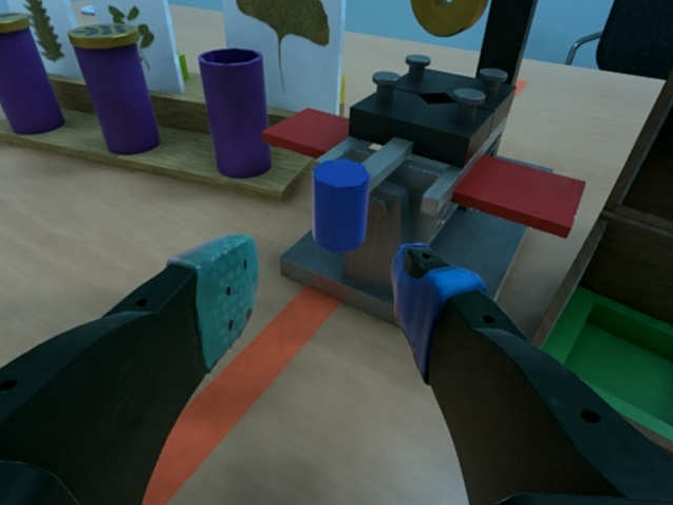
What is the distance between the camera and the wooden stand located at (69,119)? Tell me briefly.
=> Around 346 mm.
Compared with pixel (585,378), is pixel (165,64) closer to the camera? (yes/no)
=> no
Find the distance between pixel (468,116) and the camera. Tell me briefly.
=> Depth: 157 mm.
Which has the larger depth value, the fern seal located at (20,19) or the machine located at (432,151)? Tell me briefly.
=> Looks like the fern seal.
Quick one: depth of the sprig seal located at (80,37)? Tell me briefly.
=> Maybe 252 mm.
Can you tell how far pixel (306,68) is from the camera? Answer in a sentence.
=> It's roughly 281 mm from the lens.
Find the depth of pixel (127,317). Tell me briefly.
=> Roughly 75 mm.
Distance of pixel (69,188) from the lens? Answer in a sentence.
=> Its depth is about 280 mm.
